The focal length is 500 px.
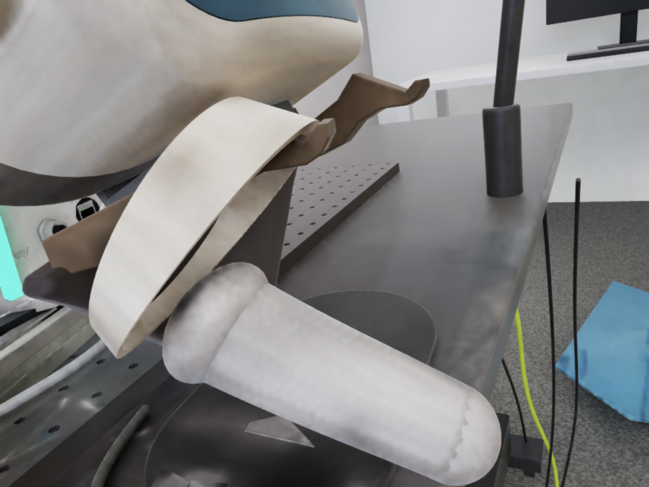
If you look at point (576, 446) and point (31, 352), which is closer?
point (31, 352)

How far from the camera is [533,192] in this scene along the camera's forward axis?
18.88 inches

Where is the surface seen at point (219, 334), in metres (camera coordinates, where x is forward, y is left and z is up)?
(0.154, 0.032, -0.028)

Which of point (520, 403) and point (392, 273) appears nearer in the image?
point (392, 273)

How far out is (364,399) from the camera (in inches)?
5.92

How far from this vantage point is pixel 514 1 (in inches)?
16.29

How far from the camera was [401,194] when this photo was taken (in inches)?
21.65

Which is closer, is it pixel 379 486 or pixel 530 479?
pixel 379 486

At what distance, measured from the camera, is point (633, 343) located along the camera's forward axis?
4.025ft

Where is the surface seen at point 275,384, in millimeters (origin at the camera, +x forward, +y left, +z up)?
(154, 15, -43)

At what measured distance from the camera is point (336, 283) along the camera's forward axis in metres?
0.362

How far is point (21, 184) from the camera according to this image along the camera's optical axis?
16.6 centimetres

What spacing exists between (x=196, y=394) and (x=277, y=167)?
0.153 m

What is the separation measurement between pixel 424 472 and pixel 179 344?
0.085 metres

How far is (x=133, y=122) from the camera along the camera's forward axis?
0.145 m

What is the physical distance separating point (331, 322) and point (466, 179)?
17.34 inches
